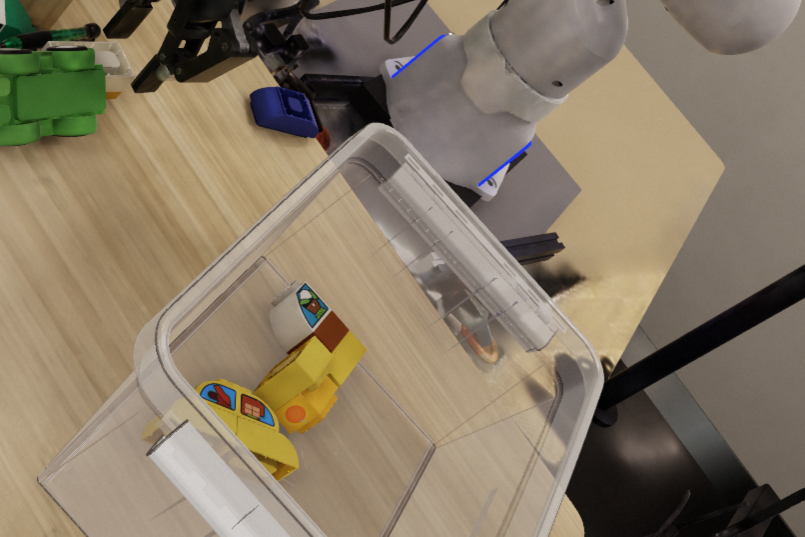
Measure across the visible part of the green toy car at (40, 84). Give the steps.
Actual size ~ 5.6 cm
Endpoints: (39, 51), (42, 135)
Size in pixels = sqrt((42 - 39)**2 + (135 - 51)**2) = 84 px
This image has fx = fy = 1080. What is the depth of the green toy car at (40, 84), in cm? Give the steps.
Depth = focal length * actual size / size in pixels = 1080 * 5.6 / 84 = 72.0 cm
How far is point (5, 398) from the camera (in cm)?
60.9
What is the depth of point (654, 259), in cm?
149.8
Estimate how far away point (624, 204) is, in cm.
154.0
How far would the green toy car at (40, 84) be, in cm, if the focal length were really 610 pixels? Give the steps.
Depth = focal length * actual size / size in pixels = 610 * 5.6 / 84 = 40.7 cm
